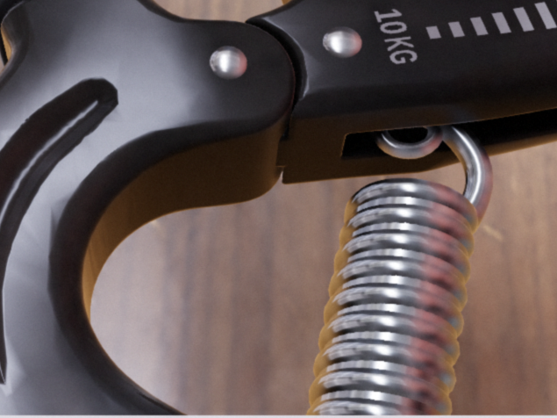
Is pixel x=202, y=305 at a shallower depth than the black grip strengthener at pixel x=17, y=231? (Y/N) N
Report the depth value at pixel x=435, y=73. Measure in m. In this image, the depth of pixel x=435, y=73 is roughly 0.12 metres.
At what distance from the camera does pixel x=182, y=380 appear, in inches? The depth of pixel x=182, y=380 is 9 inches.
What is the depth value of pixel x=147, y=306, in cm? Looking through the camera, pixel x=147, y=306 is about 23 centimetres away.
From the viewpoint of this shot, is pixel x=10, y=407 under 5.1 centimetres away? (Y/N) N
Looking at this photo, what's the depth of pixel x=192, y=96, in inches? Pixel x=192, y=96 appears at a camera distance of 4 inches.
